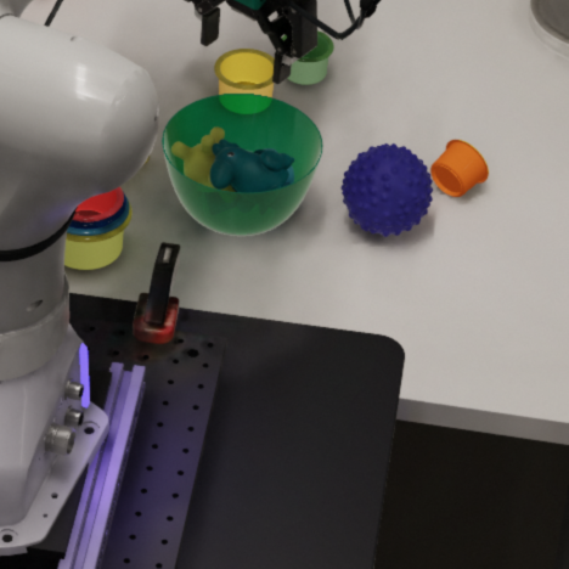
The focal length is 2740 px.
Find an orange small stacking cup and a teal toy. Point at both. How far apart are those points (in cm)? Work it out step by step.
Orange small stacking cup: at (461, 158), depth ≈ 262.1 cm
Teal toy: at (232, 170), depth ≈ 253.7 cm
Gap in the image plane ≈ 22.3 cm
Depth gap = 262.1 − 253.7 = 8.4 cm
Straight-line distance = √(gap in the image plane² + depth gap²) = √(22.3² + 8.4²) = 23.8 cm
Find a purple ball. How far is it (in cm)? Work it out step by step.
Pixel: (398, 202)
Edge pixels: (353, 160), (420, 219)
Apparent size = √((420 − 353)² + (219 − 160)²) = 89 px
True size ≈ 8.4 cm
Distance from the camera = focal length × true size / apparent size = 2740 × 8.4 / 89 = 258.6 cm
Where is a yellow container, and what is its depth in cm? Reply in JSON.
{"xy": [102, 247], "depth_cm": 254.1}
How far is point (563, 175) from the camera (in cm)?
267.3
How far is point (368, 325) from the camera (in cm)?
250.9
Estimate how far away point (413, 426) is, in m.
3.28
